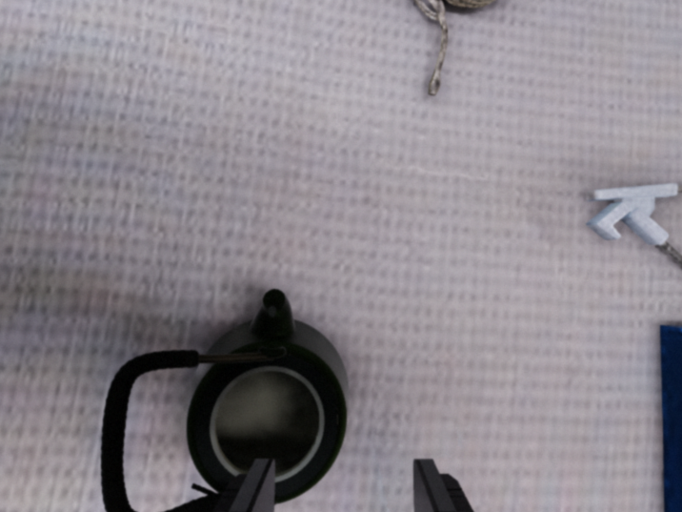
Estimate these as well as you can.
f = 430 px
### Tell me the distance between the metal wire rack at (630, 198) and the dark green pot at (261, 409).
30.0cm

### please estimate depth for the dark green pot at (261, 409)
28.6cm

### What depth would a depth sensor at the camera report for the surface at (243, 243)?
28.8cm

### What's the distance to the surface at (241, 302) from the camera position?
28.8cm

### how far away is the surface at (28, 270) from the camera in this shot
27.2cm

